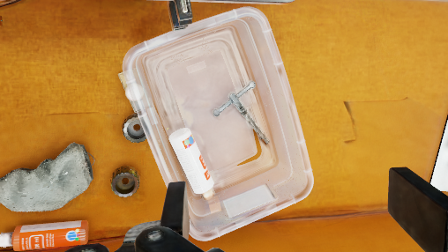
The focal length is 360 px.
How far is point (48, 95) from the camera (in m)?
0.714
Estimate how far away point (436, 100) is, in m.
0.942
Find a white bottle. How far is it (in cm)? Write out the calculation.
Position in the image: (185, 138)
Edge pixels: (177, 130), (205, 191)
Size in the image = sqrt((205 - 177)^2 + (191 - 130)^2) = 67 px
Actual size: about 14.5 cm
Distance from the camera = focal length * actual size / size in the image = 360 * 14.5 / 67 = 77.9 cm
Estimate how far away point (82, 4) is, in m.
0.725
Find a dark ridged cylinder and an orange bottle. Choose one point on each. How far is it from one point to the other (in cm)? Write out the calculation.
Dark ridged cylinder: at (127, 189), depth: about 77.1 cm
Orange bottle: at (69, 234), depth: about 73.2 cm
Gap across the image: about 13.6 cm
Depth gap = 77.1 - 73.2 = 3.9 cm
Total distance = sqrt(gap across the image^2 + depth gap^2) = sqrt(13.6^2 + 3.9^2) = 14.1 cm
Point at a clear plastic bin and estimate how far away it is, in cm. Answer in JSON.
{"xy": [200, 77], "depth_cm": 77.1}
